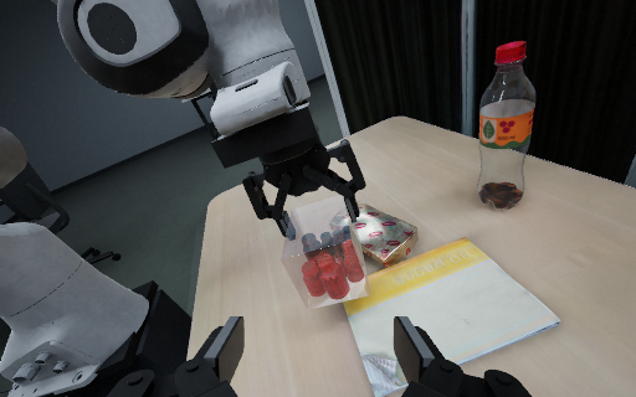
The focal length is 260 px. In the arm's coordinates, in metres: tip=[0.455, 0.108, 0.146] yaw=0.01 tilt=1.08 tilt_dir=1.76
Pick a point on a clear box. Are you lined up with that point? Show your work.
Clear box: at (312, 238)
Spot straight below the gripper: below the image
Error right in the image ≈ -0.023 m
Error up in the image ≈ 0.133 m
Image right, in the arm's axes = (cos(yaw), sin(yaw)) = (cos(0.01), sin(0.01)) = (1.000, 0.010)
Image up, in the arm's axes = (-sin(yaw), cos(yaw)) = (-0.010, 1.000)
Move = error right × image right + error up × image up = -0.023 × (1.000, 0.010) + 0.133 × (-0.010, 1.000) = (-0.024, 0.133) m
New position = tip + move = (0.455, 0.108) + (-0.024, 0.133) = (0.431, 0.241) m
Distance to move = √((-0.024)² + 0.133²) = 0.135 m
Lined up (within 0.02 m)? 0.135 ≥ 0.02, so no
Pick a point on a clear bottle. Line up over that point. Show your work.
Clear bottle: at (516, 109)
Spot straight below the gripper: below the image
Error right in the image ≈ 0.256 m
Error up in the image ≈ 0.247 m
Image right, in the arm's axes = (cos(yaw), sin(yaw)) = (cos(0.01), sin(0.01)) = (1.000, 0.010)
Image up, in the arm's axes = (-sin(yaw), cos(yaw)) = (-0.010, 1.000)
Move = error right × image right + error up × image up = 0.256 × (1.000, 0.010) + 0.247 × (-0.010, 1.000) = (0.254, 0.250) m
New position = tip + move = (0.455, 0.108) + (0.254, 0.250) = (0.709, 0.358) m
Distance to move = √(0.254² + 0.250²) = 0.356 m
Lined up already (within 0.02 m)? 0.356 ≥ 0.02, so no
